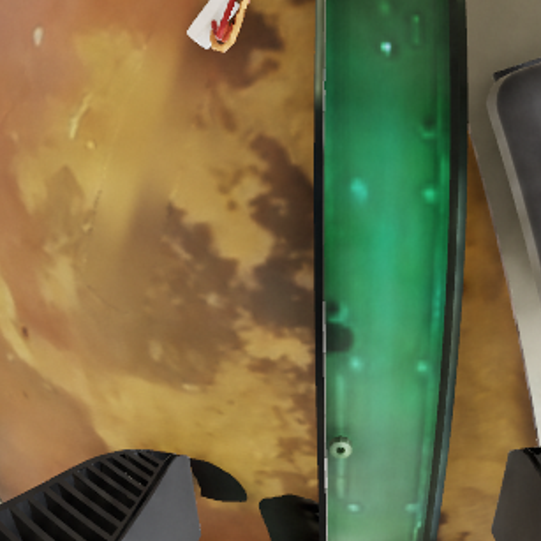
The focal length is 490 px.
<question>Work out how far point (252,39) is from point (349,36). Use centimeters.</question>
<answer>5</answer>
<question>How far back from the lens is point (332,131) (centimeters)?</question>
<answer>11</answer>
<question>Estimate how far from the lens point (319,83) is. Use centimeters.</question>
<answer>11</answer>
